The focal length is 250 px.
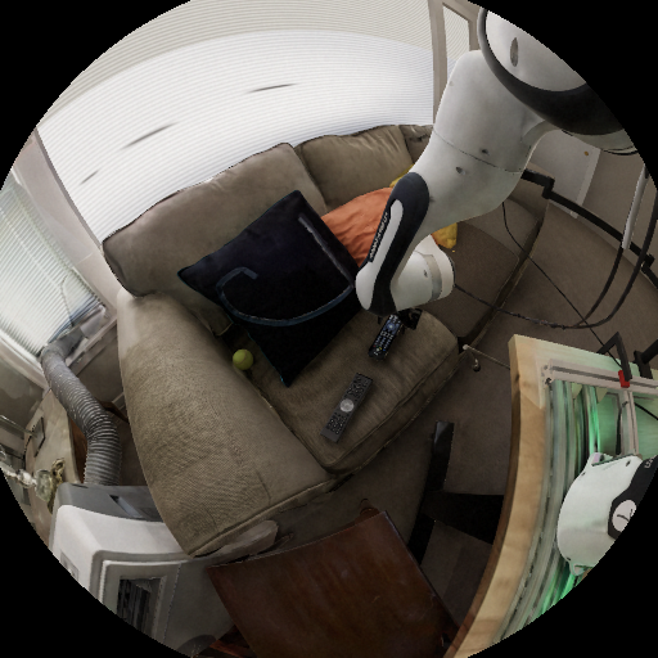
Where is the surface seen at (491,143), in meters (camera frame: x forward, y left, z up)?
(0.135, -0.139, 0.159)

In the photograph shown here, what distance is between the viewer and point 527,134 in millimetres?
109

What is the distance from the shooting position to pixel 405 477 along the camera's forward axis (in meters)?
0.831

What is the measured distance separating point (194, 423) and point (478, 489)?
1.058 metres

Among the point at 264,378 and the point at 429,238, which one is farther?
the point at 264,378

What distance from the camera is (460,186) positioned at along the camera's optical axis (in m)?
0.188

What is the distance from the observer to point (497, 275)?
2.569ft

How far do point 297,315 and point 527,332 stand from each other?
4.379 ft

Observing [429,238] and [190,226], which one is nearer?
[429,238]

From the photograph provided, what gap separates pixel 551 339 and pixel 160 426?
1787 millimetres

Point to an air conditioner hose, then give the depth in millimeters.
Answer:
[72, 393], 487 millimeters

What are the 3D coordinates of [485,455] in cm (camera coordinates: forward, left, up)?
(81.1, -67.2, -54.5)

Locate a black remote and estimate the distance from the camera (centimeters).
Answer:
[387, 333], 67.8 centimeters

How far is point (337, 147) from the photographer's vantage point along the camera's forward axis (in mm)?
744

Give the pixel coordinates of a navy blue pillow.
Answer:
(267, 274)

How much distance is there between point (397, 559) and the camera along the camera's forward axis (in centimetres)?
28.6

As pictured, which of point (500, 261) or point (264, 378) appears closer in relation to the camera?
point (264, 378)

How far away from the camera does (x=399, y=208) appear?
0.246 meters

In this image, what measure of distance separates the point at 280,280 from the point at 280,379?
0.940 ft

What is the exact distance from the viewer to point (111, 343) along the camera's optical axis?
3.060ft
